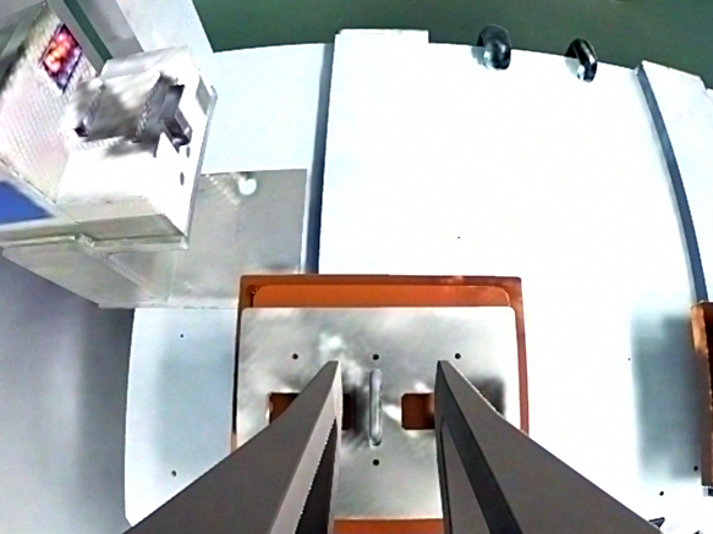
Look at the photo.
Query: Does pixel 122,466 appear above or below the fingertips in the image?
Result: Below
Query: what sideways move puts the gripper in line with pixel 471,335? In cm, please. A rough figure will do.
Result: 4 right
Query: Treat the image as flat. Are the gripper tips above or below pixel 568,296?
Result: Below
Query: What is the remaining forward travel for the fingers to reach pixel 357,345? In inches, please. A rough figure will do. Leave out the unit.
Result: 3
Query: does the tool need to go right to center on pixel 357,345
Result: No
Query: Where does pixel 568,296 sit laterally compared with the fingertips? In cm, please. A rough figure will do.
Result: 20 right
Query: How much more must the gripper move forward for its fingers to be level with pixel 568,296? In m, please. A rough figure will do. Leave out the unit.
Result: 0.31
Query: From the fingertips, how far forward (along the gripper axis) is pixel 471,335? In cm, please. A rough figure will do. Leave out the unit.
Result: 9
